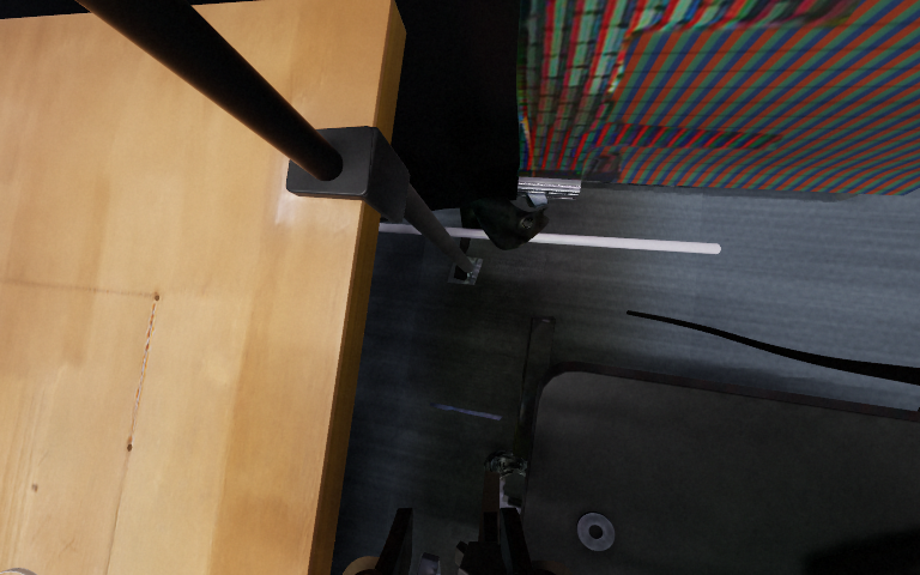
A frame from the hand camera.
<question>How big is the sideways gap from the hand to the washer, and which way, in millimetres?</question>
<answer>80 to the right</answer>
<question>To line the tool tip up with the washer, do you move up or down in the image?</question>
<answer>down</answer>
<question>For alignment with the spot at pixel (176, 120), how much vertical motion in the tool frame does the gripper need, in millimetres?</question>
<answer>241 up</answer>
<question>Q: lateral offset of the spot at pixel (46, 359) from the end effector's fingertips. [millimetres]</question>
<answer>305 to the left</answer>
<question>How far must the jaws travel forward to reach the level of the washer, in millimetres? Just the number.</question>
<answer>25</answer>
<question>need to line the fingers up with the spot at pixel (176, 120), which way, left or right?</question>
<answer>left</answer>
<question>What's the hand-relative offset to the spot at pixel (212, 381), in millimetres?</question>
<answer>160 to the left; 57 up; 47 forward</answer>
